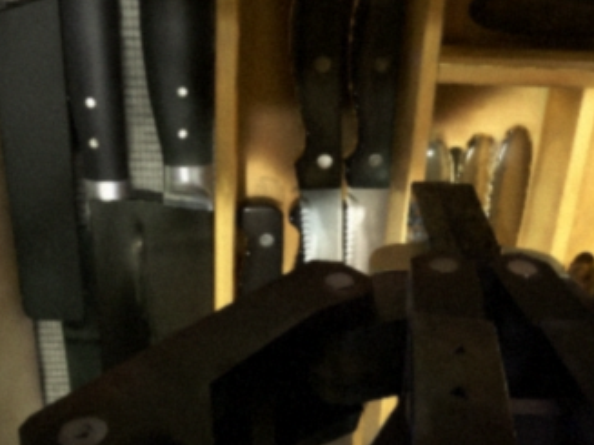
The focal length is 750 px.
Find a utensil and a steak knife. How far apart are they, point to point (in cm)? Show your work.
Utensil: pixel (551, 13), depth ~ 27.8 cm
Steak knife: pixel (375, 6), depth ~ 27.9 cm
Gap in the image plane ~ 6.5 cm
Depth gap = 27.9 - 27.8 = 0.1 cm
Distance = sqrt(gap in the image plane**2 + depth gap**2) = sqrt(6.5**2 + 0.1**2) = 6.5 cm
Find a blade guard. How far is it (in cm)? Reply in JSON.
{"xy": [60, 286], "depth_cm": 32.3}
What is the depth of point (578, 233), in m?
0.33
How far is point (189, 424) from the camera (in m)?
0.09
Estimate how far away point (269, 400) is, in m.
0.11
